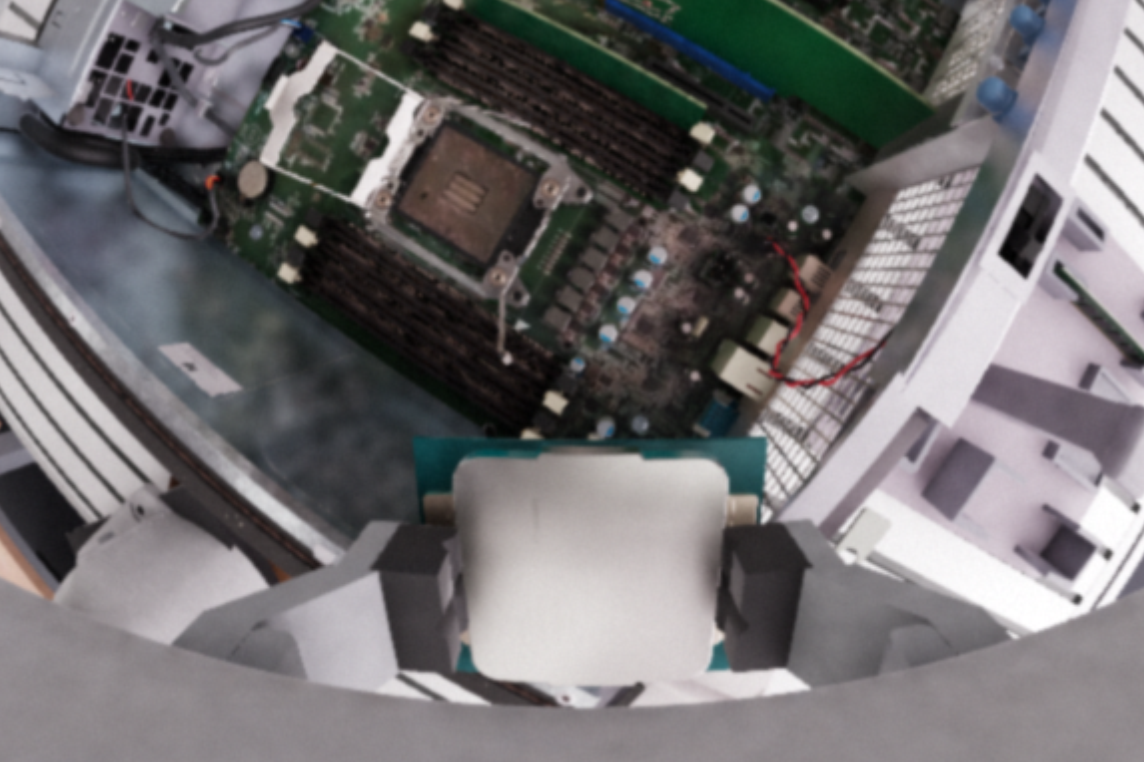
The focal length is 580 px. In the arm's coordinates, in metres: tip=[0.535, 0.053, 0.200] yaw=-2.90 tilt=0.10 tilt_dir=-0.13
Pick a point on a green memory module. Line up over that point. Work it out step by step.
Green memory module: at (1101, 324)
Going straight down, the gripper lands at: (625, 366)
Error right in the image ≈ 0.288 m
Error up in the image ≈ 0.022 m
Image right, in the arm's axes = (cos(yaw), sin(yaw)) = (cos(-2.90), sin(-2.90)) = (-0.971, -0.239)
Image up, in the arm's axes = (-sin(yaw), cos(yaw)) = (0.239, -0.971)
Move = error right × image right + error up × image up = 0.288 × (-0.971, -0.239) + 0.022 × (0.239, -0.971) = (-0.274, -0.090) m
New position = tip + move = (0.535, 0.053) + (-0.274, -0.090) = (0.261, -0.037) m
Distance to move = √((-0.274)² + (-0.090)²) = 0.288 m
Lined up already (within 0.02 m)? 0.288 ≥ 0.02, so no
